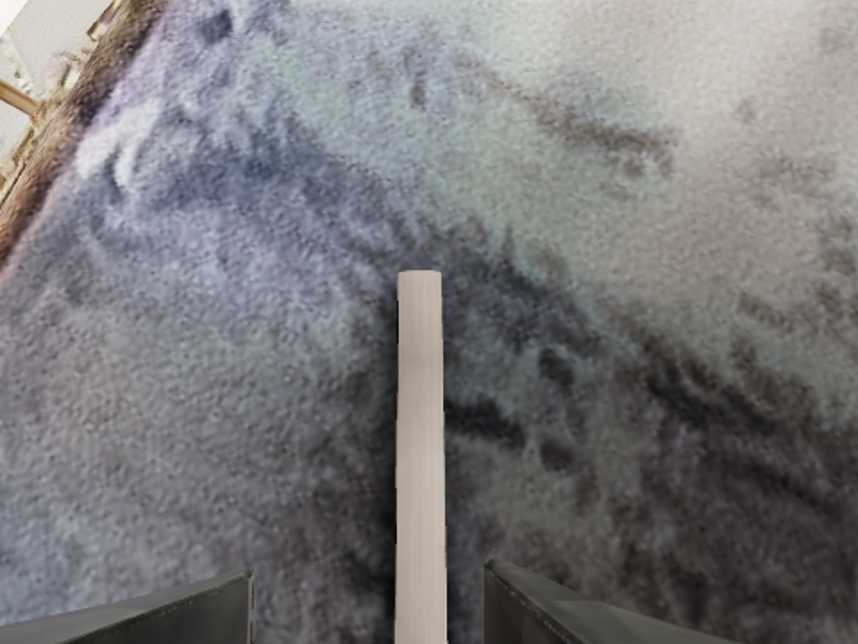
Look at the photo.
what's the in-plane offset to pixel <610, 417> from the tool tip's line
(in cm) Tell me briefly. 5.9 cm to the right and 2.7 cm up.
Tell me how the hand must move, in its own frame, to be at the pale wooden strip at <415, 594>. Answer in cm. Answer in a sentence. The gripper should go 0.8 cm to the right, 1.1 cm down and 1.8 cm forward.
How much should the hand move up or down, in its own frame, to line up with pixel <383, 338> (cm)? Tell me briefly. 4.7 cm up in the wrist view.
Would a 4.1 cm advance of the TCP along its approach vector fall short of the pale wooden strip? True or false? false
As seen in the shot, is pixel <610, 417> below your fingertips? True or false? False.
